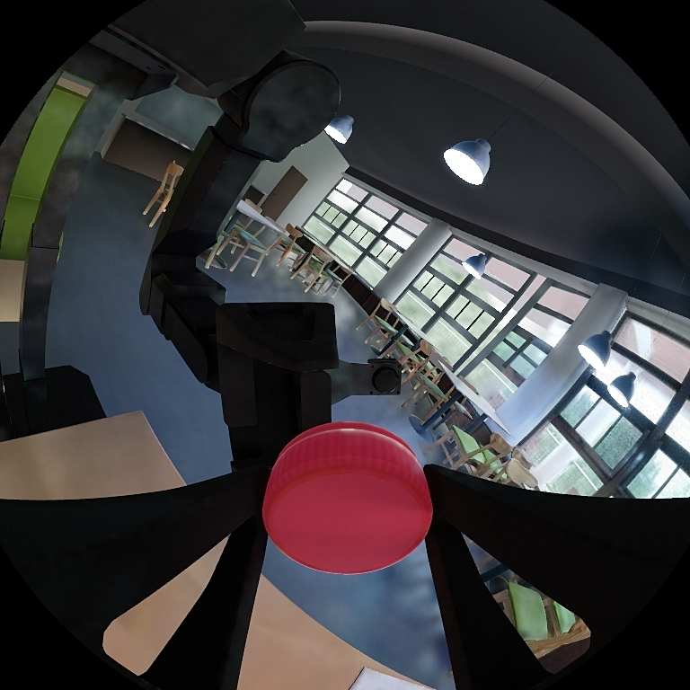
Query: Which lies at a shorter distance from the camera: point (236,171) or point (159,232)?
Result: Point (236,171).
Query: Check: point (183,399) nearer than 300 centimetres to camera?
Result: Yes.
Query: Point (273,361) is it farther from camera than point (177,268)?
Result: No.
Query: Give the depth of point (194,414) relative to the camera. Give it in centimeters.
Result: About 118.4 centimetres.
Query: From the camera's point of view, is point (214,414) more than 300 centimetres away?
Result: No.
